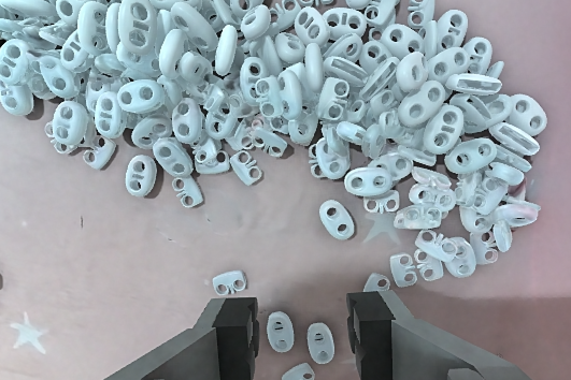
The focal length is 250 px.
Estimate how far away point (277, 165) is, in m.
0.134
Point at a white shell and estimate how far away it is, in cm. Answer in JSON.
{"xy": [280, 345], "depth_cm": 14.1}
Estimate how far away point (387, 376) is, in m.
0.066
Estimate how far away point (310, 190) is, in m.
0.134
